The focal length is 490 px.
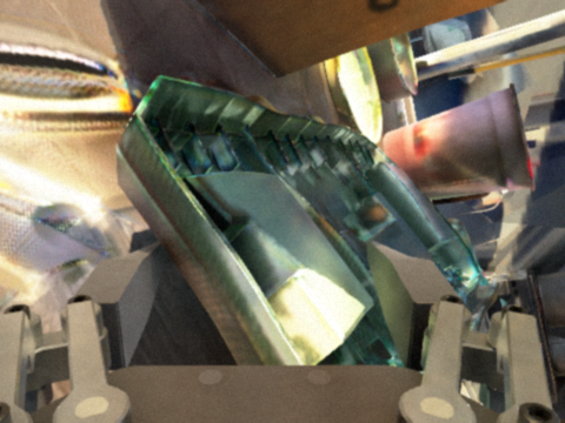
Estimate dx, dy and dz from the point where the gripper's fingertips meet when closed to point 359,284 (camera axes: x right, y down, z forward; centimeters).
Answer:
(3.6, 1.7, 0.9)

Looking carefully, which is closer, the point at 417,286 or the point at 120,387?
the point at 120,387

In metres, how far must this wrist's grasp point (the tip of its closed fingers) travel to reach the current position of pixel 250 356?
0.050

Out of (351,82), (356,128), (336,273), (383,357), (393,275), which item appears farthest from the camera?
(351,82)

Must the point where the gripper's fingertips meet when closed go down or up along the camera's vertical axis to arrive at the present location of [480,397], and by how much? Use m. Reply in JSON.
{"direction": "down", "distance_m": 0.032}

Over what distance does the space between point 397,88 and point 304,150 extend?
0.341 metres

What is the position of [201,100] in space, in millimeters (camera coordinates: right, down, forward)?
(-33, -46, 200)

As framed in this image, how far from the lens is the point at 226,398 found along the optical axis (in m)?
0.085

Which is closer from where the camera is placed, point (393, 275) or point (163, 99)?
point (393, 275)

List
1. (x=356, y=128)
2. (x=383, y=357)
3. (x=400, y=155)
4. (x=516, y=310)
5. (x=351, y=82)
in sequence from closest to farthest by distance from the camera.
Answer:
(x=516, y=310) → (x=383, y=357) → (x=356, y=128) → (x=351, y=82) → (x=400, y=155)

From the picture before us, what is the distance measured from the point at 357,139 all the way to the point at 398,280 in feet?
0.985

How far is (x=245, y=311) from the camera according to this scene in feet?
0.459

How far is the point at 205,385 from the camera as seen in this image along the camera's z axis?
0.088 m

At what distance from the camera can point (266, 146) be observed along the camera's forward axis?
26.6 cm

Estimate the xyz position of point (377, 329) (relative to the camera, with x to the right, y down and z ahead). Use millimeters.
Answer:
(42, 52, 218)

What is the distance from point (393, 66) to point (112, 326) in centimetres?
52.4

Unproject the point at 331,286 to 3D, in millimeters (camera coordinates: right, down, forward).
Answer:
(16, 25, 162)

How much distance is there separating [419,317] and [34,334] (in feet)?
0.298

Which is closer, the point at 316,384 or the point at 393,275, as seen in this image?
the point at 316,384

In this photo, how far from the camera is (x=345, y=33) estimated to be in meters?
0.303

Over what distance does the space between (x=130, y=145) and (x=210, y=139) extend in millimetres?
70

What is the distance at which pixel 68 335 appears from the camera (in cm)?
9.2

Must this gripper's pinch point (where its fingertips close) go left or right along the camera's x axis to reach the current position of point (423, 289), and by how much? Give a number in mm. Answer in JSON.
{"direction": "right", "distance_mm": 43}

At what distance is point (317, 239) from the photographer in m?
0.192

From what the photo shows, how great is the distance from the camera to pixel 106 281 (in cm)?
13.1

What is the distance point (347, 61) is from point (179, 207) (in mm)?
409

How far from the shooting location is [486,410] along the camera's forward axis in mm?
83
